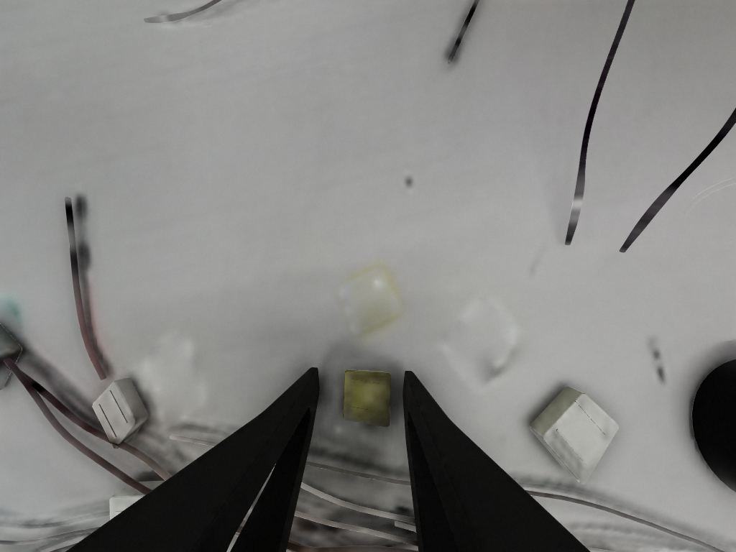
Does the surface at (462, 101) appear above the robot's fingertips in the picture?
Yes.
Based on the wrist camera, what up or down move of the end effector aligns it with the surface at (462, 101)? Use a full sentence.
The TCP, moving up or down in the tool frame to center on the surface at (462, 101), needs to go 4.6 in up.
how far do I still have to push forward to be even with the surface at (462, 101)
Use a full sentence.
Counting only the direction the gripper points, the surface at (462, 101) is ahead of the jaw tips by 2.7 in.
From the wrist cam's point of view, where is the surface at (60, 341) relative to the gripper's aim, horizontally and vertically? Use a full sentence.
Getting the TCP in line with the surface at (60, 341) takes 5.6 in left and 0.4 in up.
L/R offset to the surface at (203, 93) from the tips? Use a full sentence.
The lateral shift required before the jaws line up with the surface at (203, 93) is 3.4 in left.
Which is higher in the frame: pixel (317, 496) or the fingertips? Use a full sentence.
In the frame, the fingertips appear higher than pixel (317, 496).
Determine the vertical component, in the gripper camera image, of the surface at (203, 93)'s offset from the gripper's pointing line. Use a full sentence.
The gripper-frame vertical offset from the gripper line to the surface at (203, 93) comes out to 4.8 in up.
